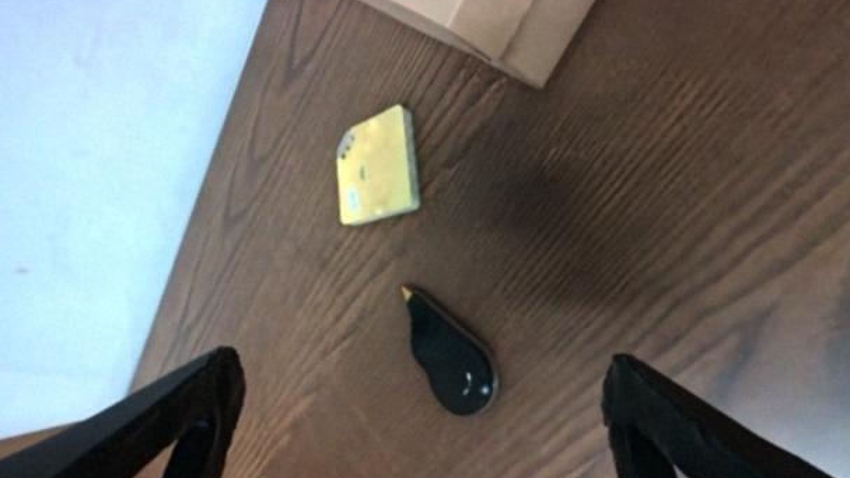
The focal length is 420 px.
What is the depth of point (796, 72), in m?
0.180
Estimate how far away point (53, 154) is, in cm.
45.9
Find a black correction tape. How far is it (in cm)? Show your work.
Location: (453, 376)
Opposite edges: (418, 291), (482, 410)
Size in the image = sqrt((482 - 418)^2 + (410 - 291)^2) = 135 px
Actual size: about 9.0 cm
Depth = focal length * actual size / size in the image = 420 * 9.0 / 135 = 28.0 cm
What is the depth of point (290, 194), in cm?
43.4
